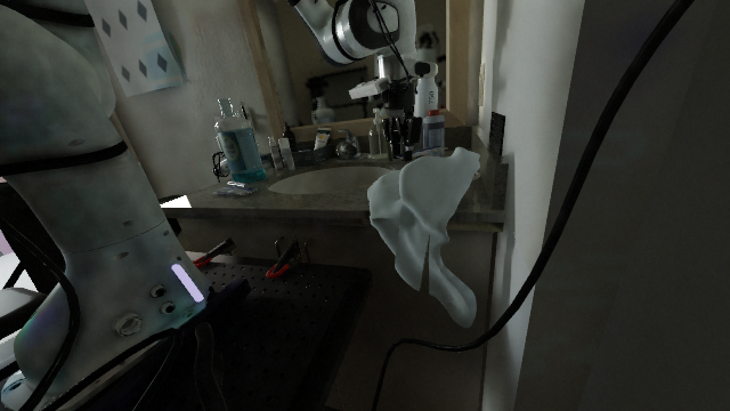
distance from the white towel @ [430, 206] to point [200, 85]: 133 cm
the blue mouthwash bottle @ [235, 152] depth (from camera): 78 cm
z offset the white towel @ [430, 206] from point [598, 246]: 15 cm
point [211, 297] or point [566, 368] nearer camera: Point [566, 368]
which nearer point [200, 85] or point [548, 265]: Point [548, 265]
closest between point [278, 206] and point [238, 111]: Point [278, 206]
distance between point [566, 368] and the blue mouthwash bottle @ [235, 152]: 90 cm
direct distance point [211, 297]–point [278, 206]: 23 cm
